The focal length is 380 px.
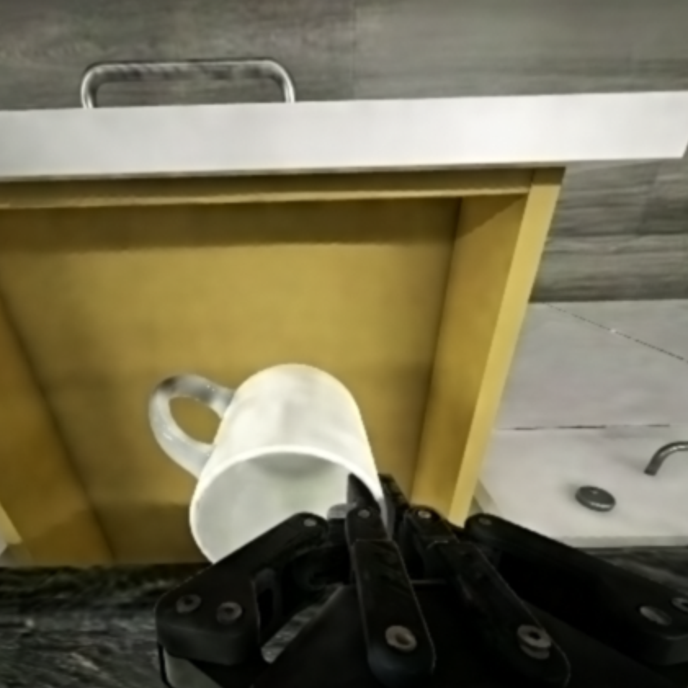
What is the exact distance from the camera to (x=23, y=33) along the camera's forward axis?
0.83 m

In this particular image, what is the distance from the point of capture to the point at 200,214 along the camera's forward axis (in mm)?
259

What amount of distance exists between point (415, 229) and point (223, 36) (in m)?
0.80

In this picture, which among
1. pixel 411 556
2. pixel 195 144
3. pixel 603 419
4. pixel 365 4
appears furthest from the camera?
pixel 365 4

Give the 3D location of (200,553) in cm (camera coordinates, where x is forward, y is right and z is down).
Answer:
(33.2, -15.4, 22.7)

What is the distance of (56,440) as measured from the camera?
10.91 inches

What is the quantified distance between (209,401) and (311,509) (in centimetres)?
7.9

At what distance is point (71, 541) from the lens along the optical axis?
26.6cm

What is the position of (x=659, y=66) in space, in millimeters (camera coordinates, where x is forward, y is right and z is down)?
(984, 582, -467)

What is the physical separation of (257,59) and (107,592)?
0.29m

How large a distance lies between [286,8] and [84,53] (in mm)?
387

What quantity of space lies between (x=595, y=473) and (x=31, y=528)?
46.0cm

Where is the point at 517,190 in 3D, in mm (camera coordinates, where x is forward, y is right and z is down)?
(200, 71, -55)

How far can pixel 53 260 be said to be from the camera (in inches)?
9.97

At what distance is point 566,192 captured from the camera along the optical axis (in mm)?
1023

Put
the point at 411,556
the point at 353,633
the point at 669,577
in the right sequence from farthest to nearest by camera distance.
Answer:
the point at 669,577, the point at 411,556, the point at 353,633

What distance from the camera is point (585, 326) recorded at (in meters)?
0.78

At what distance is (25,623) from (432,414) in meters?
0.30

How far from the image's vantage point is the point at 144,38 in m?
0.85

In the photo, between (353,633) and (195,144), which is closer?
(353,633)

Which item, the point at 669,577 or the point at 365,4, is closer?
the point at 669,577

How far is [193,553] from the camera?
332 mm

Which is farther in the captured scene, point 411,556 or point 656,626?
point 411,556
